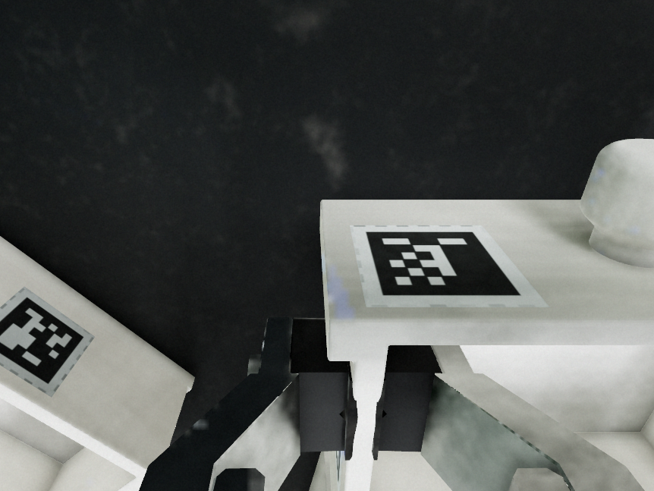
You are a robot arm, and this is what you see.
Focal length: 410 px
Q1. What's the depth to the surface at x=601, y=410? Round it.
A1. approximately 13 cm

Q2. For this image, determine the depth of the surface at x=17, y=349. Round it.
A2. approximately 11 cm

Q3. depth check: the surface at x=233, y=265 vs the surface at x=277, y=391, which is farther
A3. the surface at x=233, y=265

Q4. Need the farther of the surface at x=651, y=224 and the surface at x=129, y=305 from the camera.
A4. the surface at x=129, y=305

